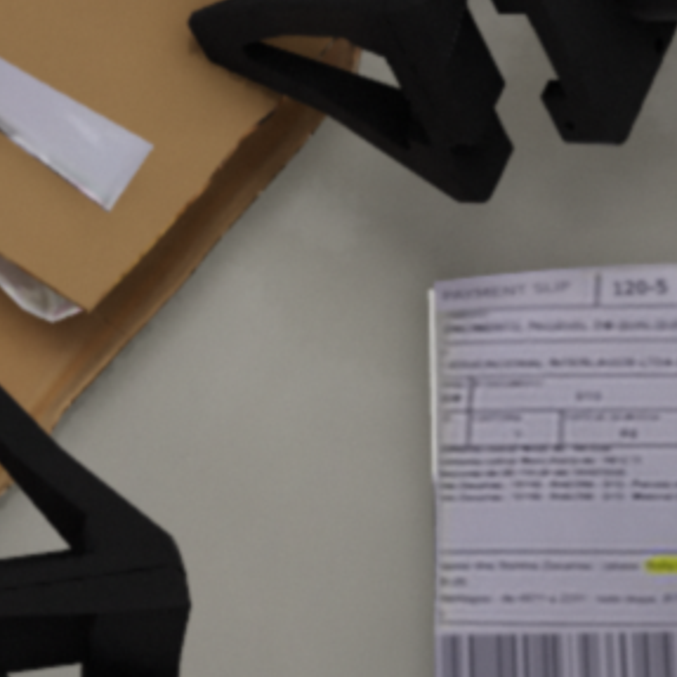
Who's farther from the camera here, the point at (50, 647) or the point at (607, 395)?
The point at (607, 395)
How far does the camera sit from the point at (102, 3)?
About 0.905m
the depth at the folded printed paper seen at (576, 428)?
About 0.916m
Checking: how far is the point at (218, 36) from my camera right now?
About 0.888m
If I drew a straight line from the folded printed paper seen at (576, 428) to the point at (673, 307), how long would it be?
About 0.037m
Q: distance between the point at (218, 36) and the point at (647, 616)?
About 0.170m
If I'm looking through this camera, how far away is the point at (673, 307)?
About 0.919m
the depth at the point at (647, 616)?
About 0.902m
